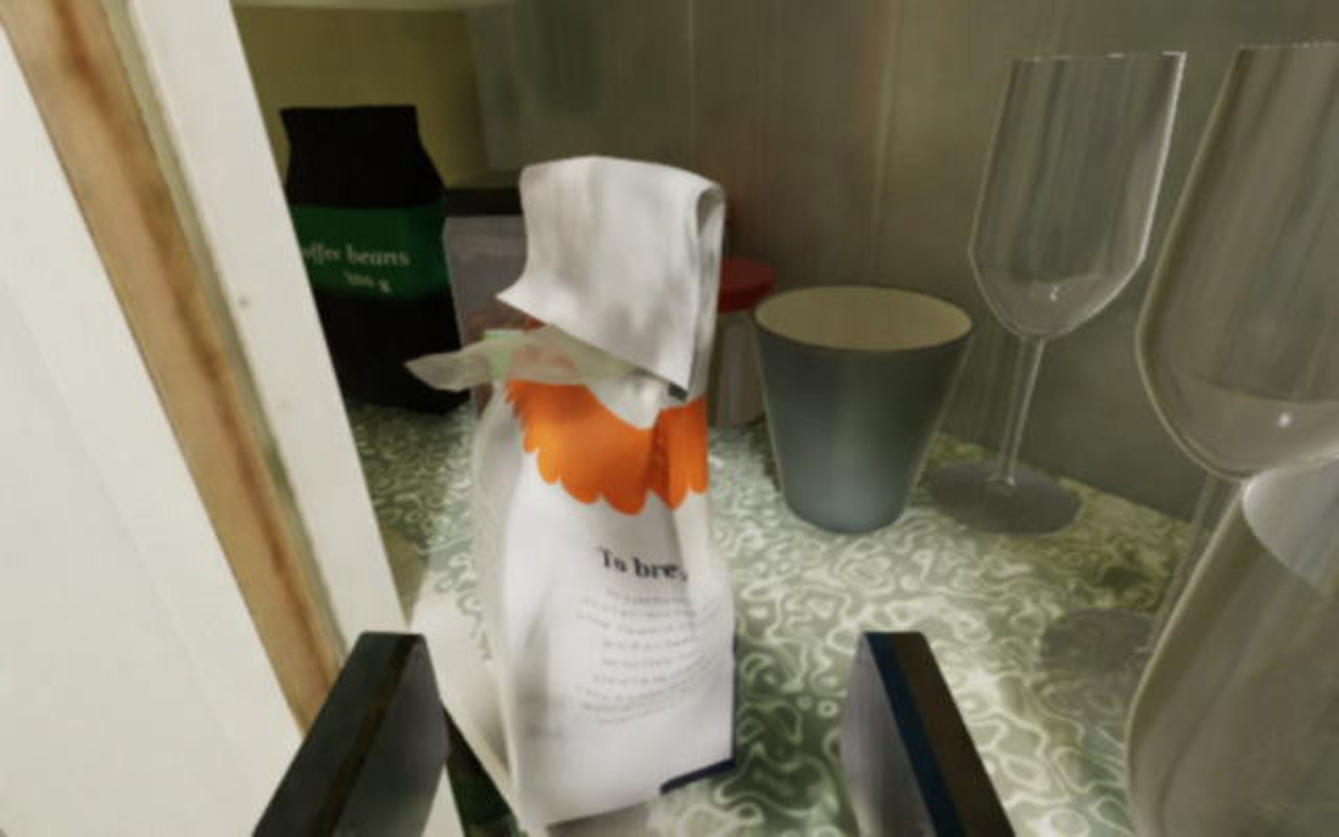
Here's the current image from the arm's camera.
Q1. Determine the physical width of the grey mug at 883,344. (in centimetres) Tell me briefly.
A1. Probably around 7.7 centimeters.

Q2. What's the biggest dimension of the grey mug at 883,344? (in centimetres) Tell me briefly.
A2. My estimate is 12.6 centimeters.

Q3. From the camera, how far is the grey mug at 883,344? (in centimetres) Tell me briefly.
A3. About 34.8 centimeters.

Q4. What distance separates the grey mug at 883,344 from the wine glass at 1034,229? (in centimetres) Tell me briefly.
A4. Close to 9.7 centimeters.

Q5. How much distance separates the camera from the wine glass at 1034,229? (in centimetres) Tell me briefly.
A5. Roughly 26.3 centimeters from the viewpoint.

